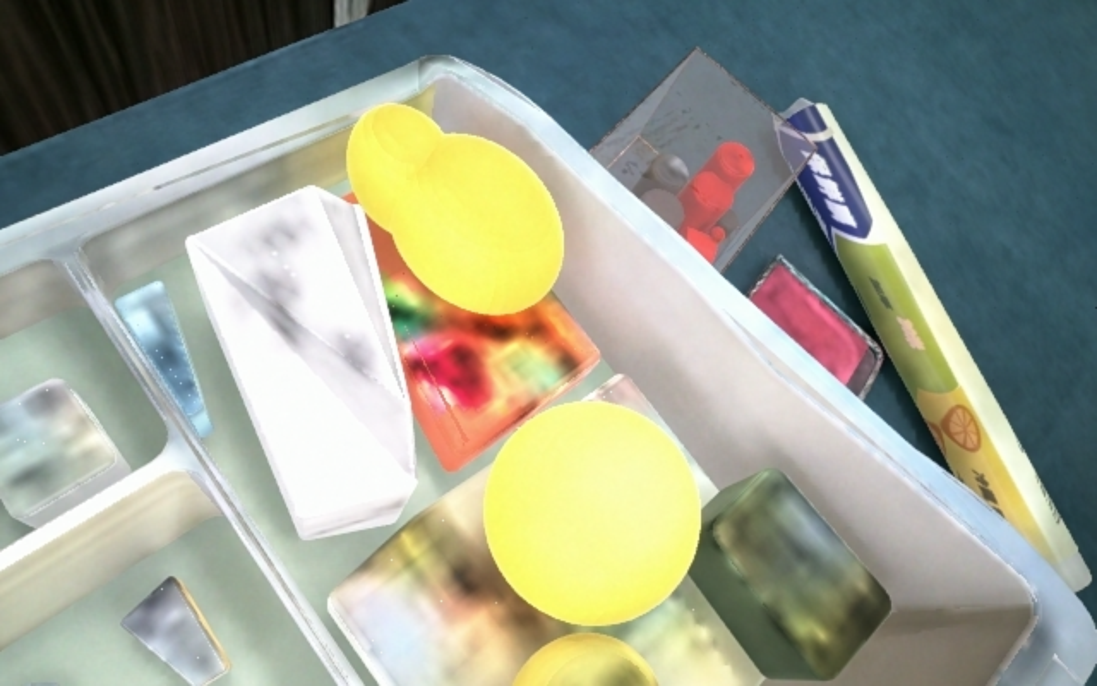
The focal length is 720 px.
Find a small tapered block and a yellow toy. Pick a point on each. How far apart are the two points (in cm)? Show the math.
Small tapered block: pixel (165, 631), depth ≈ 11.2 cm
Yellow toy: pixel (415, 189), depth ≈ 11.9 cm
Gap in the image plane ≈ 8.0 cm
Depth gap = 11.9 − 11.2 = 0.7 cm
Straight-line distance = √(gap in the image plane² + depth gap²) = √(8.0² + 0.7²) = 8.0 cm
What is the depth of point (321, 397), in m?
0.11
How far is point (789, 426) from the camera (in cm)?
12.5
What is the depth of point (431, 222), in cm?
11.8
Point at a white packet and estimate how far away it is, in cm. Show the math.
Position in the image: (256, 288)
Edge pixels: (266, 204), (373, 526)
Apparent span = √((373 − 266)² + (526 − 204)²) = 339 px
Real span ≈ 5.6 cm
Depth = focal length × real span ÷ apparent span = 720 × 5.6 ÷ 339 = 11.9 cm
